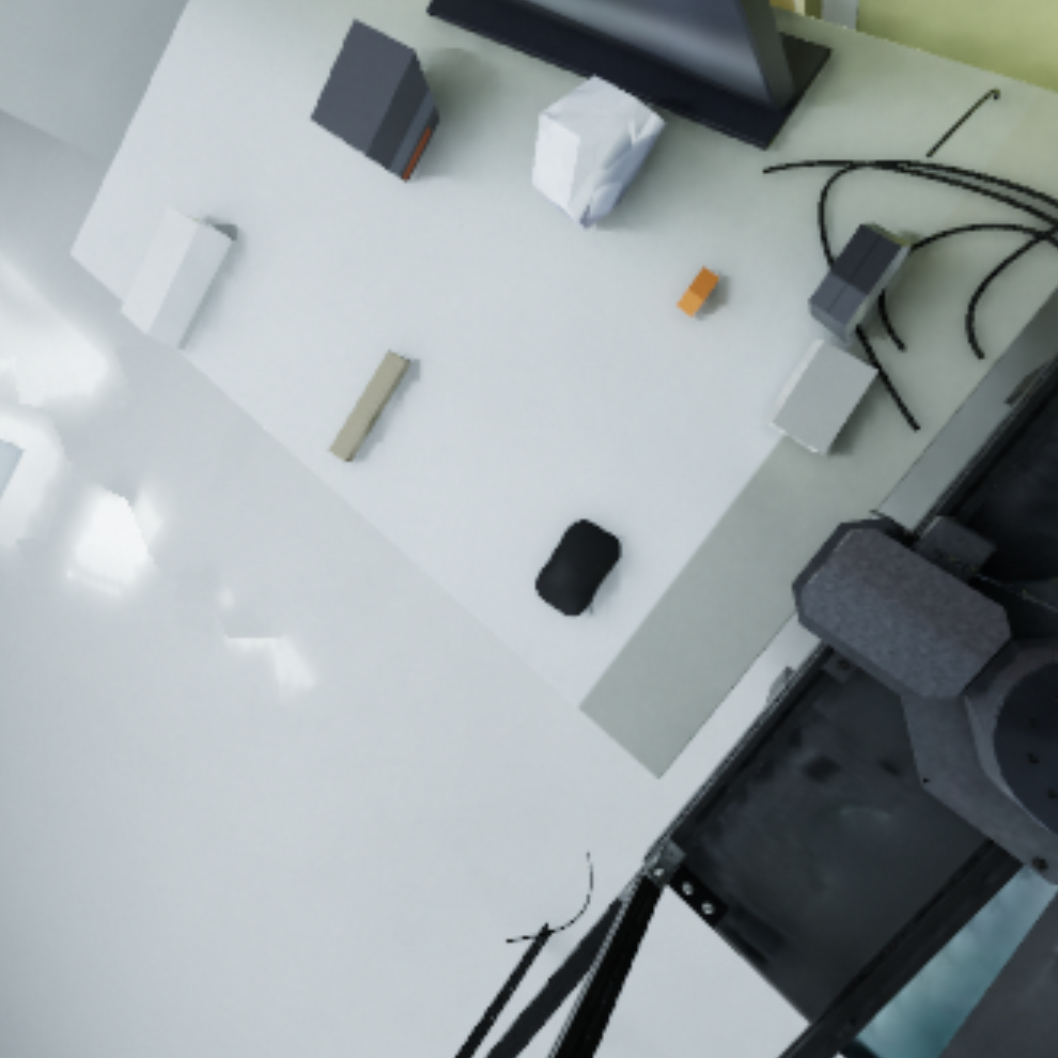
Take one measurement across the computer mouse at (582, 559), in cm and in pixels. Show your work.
Physical size ≈ 9.5 cm
Edge pixels: (551, 608), (602, 529)
Size in the image = √((602 − 551)² + (608 − 529)²) = 94 px
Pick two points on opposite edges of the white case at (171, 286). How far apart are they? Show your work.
Physical size ≈ 17.3 cm
Edge pixels: (147, 334), (204, 221)
Size in the image = √((204 − 147)² + (334 − 221)²) = 127 px
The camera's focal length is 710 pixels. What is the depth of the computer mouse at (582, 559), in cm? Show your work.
Distance = focal length × physical size ÷ size in the image = 710 × 9.5 ÷ 94 = 71.8 cm
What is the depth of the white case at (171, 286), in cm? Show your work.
Distance = focal length × physical size ÷ size in the image = 710 × 17.3 ÷ 127 = 96.7 cm
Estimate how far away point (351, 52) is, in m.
0.780
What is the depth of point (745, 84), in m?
0.642
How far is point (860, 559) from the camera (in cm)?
52.7
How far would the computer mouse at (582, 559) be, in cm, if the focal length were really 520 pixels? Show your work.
Distance = focal length × physical size ÷ size in the image = 520 × 9.5 ÷ 94 = 52.6 cm
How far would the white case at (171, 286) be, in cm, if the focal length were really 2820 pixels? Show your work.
Distance = focal length × physical size ÷ size in the image = 2820 × 17.3 ÷ 127 = 384.1 cm
